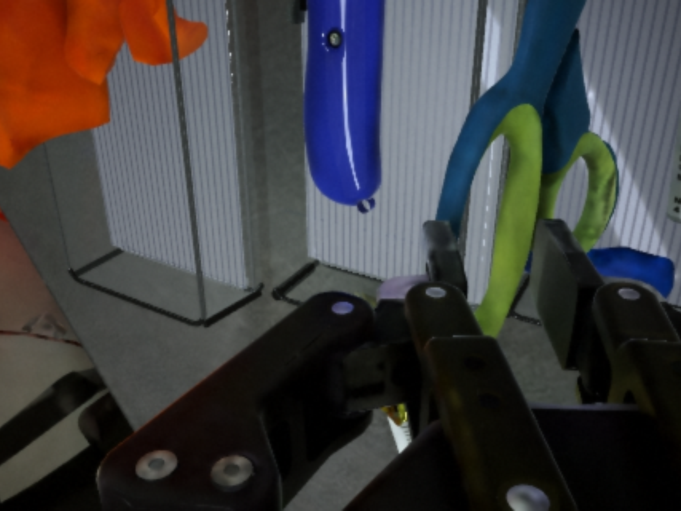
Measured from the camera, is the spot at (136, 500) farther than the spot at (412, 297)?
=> No
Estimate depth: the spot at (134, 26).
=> Roughly 19.4 centimeters from the viewpoint.
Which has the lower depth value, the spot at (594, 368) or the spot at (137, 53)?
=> The spot at (594, 368), by the look of it.
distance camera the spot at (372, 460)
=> The camera is 35.2 centimeters from the spot at (372, 460).
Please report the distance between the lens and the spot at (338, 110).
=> Somewhere near 21.3 centimeters.
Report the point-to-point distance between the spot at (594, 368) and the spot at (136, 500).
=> That's roughly 9.1 centimeters.
